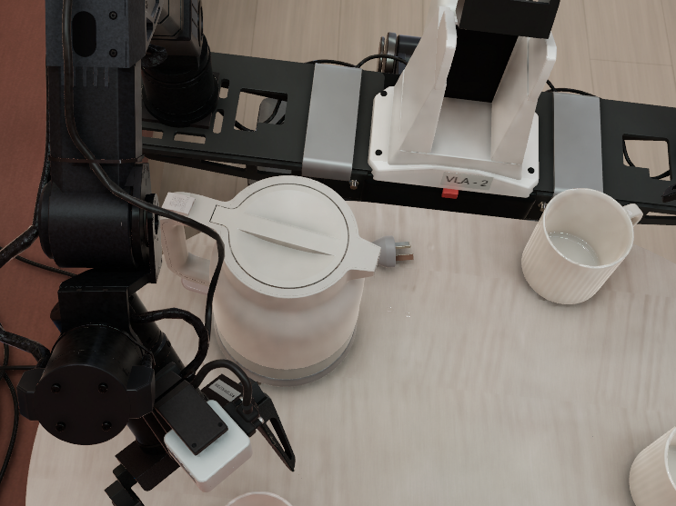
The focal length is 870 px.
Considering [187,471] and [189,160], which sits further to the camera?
[189,160]

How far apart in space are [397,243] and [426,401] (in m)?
0.173

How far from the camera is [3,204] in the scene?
128.5 cm

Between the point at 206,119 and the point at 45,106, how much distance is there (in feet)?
1.551

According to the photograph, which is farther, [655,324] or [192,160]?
[192,160]

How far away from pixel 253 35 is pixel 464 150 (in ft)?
3.886

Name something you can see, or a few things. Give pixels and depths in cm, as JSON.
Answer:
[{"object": "white kettle", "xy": [279, 256], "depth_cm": 72.4}]

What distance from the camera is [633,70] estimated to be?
6.813 ft

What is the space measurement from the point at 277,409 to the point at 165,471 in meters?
0.245

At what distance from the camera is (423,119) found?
0.915 meters

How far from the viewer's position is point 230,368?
0.551 metres

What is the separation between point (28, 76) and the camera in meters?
1.397

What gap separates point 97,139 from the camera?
0.536m

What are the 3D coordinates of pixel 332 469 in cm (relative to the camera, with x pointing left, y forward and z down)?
(0.5, 82.1, 20.6)

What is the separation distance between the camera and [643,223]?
3.529 feet

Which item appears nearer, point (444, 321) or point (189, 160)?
point (444, 321)

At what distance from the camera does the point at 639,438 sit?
85.6 cm

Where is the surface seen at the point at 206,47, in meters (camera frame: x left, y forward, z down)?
(0.145, 0.957, -0.226)
